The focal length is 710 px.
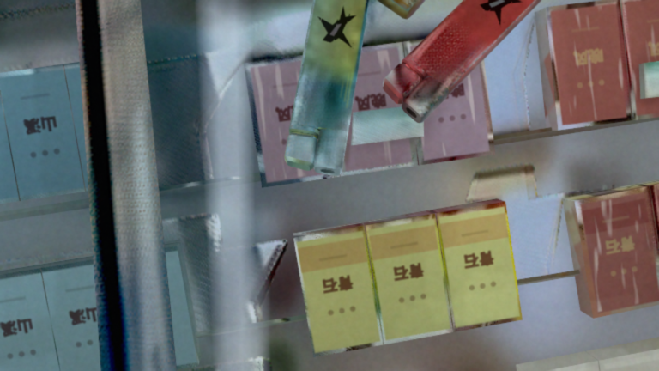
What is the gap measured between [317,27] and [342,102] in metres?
0.04

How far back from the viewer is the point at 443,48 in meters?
0.28

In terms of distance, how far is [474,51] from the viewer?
0.28 metres

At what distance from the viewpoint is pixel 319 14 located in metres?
0.29

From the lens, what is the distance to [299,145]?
0.27 m

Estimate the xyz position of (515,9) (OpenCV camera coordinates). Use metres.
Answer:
(0.076, -0.072, 0.291)

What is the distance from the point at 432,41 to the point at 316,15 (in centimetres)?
4.9

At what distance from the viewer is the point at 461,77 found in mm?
284

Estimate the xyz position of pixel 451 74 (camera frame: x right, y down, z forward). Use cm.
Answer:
(4.9, -4.4, 28.2)

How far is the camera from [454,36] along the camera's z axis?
0.29 m

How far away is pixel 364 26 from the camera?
29.1 centimetres

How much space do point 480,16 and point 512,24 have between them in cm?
1.4

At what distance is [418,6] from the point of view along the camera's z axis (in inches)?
11.72
